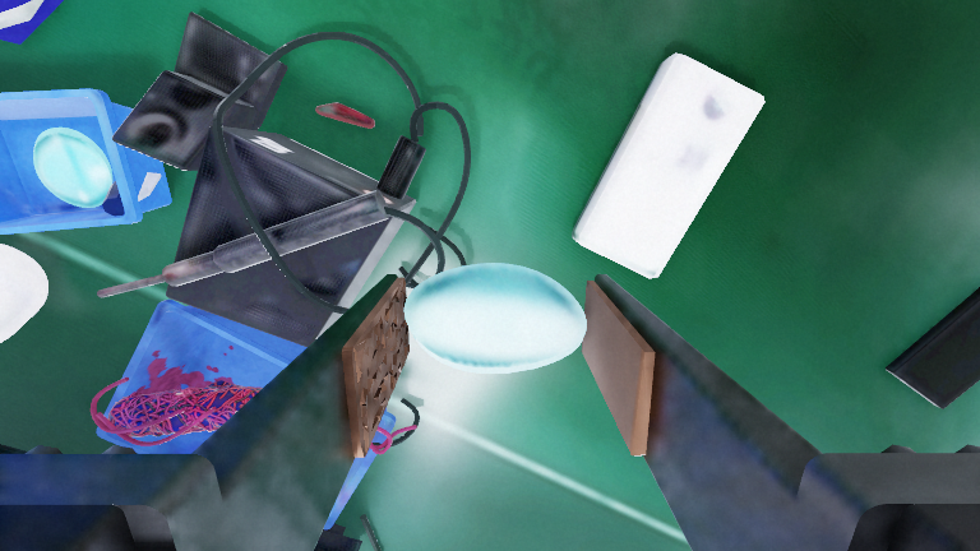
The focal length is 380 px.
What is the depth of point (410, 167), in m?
0.278
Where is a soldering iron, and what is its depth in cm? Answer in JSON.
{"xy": [333, 220], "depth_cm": 22.4}
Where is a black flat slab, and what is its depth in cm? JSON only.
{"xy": [956, 367], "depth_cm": 35.7}
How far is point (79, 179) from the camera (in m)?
0.306
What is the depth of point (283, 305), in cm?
25.7
